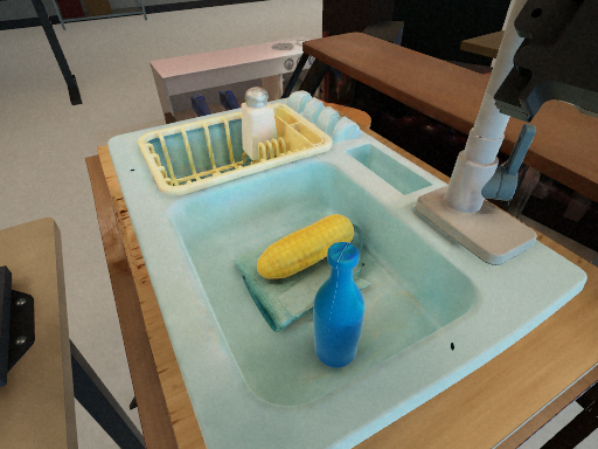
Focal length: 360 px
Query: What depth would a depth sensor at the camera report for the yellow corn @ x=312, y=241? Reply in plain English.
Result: It's roughly 29.8 centimeters from the lens.
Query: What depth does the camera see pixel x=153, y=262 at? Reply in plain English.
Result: Looks like 25.9 centimeters.
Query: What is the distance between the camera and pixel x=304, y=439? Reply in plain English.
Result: It's 17.0 centimeters away.
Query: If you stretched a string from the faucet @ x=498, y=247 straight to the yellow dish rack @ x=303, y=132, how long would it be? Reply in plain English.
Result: Straight line: 24.3 centimeters.
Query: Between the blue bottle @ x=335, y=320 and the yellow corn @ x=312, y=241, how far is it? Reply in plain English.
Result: My estimate is 9.1 centimeters.
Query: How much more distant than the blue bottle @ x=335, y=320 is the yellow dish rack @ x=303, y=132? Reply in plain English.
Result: About 19.6 centimeters further away.
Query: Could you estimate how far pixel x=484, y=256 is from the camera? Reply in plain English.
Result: I'd estimate 25.3 centimeters.
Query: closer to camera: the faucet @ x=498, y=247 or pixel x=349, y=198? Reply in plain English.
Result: The faucet @ x=498, y=247 is closer.
